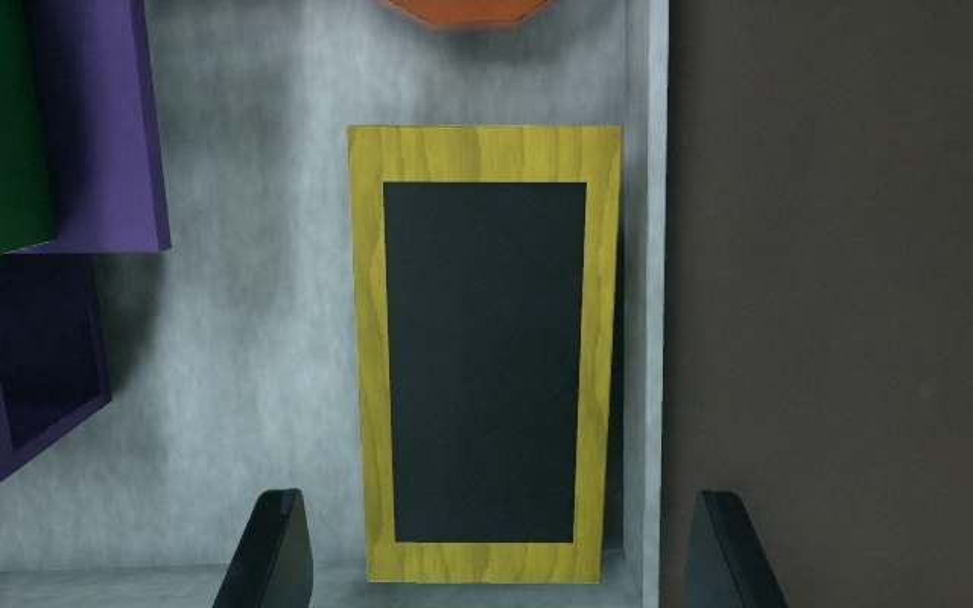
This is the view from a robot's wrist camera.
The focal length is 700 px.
| the surface at x=438, y=169 approach depth from the gripper tips | 7 millimeters |
| depth of the surface at x=821, y=552 | 160 millimeters |
| required end effector move to reach the surface at x=633, y=95 | 24 millimeters right, 64 millimeters up, 33 millimeters forward |
| sideways offset of the surface at x=438, y=169 from fingertips | 9 millimeters left |
| vertical fingertip jog to the surface at x=438, y=169 in wrist frame | 58 millimeters up |
